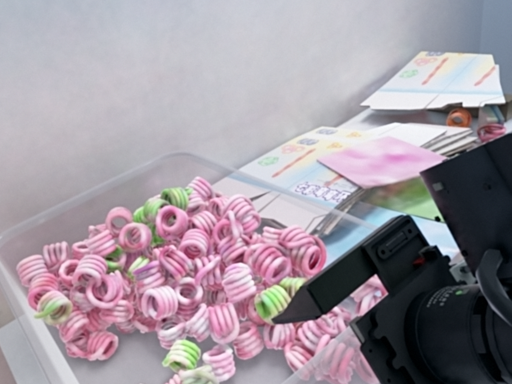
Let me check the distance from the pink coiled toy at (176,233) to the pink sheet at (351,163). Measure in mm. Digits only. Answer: 349
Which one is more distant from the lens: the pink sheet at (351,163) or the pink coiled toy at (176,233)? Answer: pink sheet
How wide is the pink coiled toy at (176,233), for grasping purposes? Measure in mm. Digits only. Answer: 43
